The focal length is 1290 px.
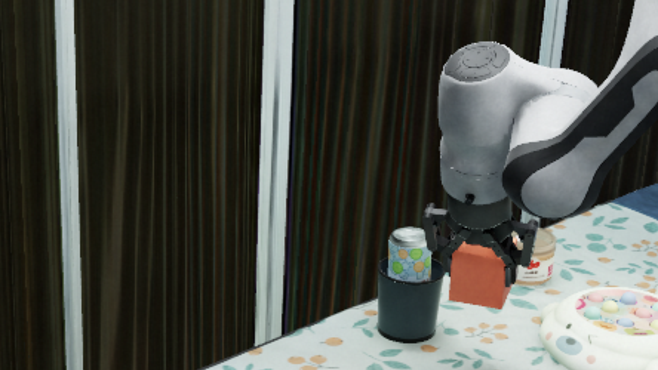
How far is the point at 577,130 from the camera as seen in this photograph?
126.0 cm

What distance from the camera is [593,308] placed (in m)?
1.713

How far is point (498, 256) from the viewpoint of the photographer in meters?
1.533

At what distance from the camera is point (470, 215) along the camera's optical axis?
1470mm

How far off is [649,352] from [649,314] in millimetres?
85

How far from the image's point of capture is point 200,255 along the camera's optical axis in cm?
215.1

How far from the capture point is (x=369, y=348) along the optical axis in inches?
67.35

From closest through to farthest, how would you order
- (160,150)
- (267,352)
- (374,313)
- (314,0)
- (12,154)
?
(12,154) → (267,352) → (374,313) → (160,150) → (314,0)

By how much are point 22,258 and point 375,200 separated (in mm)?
879

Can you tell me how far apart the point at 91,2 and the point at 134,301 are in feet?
1.619

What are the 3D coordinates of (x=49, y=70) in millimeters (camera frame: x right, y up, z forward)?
(-359, 148, 1688)

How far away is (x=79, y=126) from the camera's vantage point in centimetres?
179.5

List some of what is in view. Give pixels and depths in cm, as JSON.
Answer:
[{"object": "colourful can", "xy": [415, 259], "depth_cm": 168.8}, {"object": "dark cylindrical container", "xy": [412, 318], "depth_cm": 170.9}, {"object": "white toy", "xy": [635, 329], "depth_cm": 168.8}]

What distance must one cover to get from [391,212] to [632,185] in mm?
484

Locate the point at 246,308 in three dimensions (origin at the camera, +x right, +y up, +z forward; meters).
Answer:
(-0.147, -0.221, 2.328)

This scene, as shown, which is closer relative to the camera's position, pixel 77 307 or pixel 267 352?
pixel 267 352

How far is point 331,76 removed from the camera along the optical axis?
2264mm

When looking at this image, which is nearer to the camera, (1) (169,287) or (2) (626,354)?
(2) (626,354)
